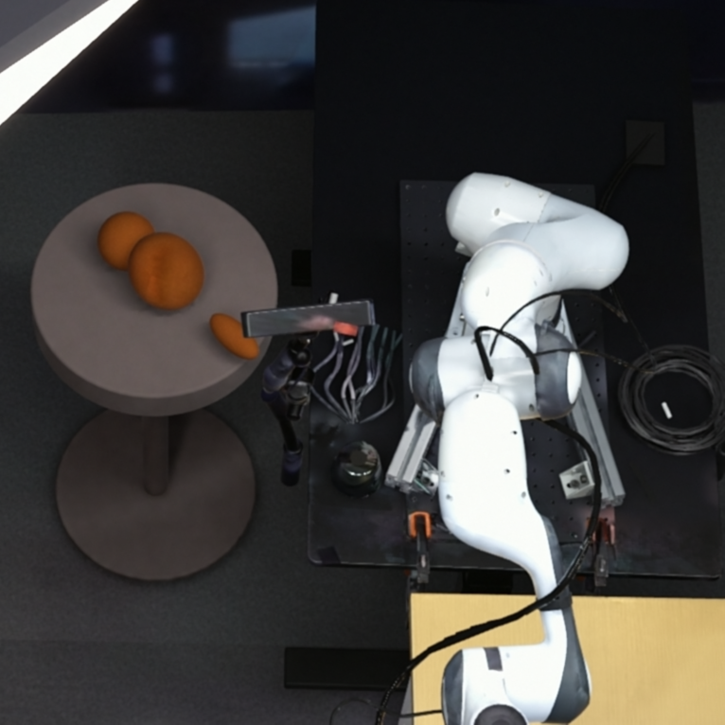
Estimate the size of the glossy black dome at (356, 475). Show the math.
Physical size ≈ 8.7 cm
Edges: (356, 441), (356, 498)
Size in the image = 498 - 441 = 57 px
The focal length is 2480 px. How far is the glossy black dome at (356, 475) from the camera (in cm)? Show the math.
Distance = focal length · physical size / size in the image = 2480 · 8.7 / 57 = 378.5 cm
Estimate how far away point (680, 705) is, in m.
3.515
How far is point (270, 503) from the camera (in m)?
4.454
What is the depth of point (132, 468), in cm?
445.6
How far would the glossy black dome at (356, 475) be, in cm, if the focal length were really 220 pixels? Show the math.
Distance = focal length · physical size / size in the image = 220 · 8.7 / 57 = 33.6 cm
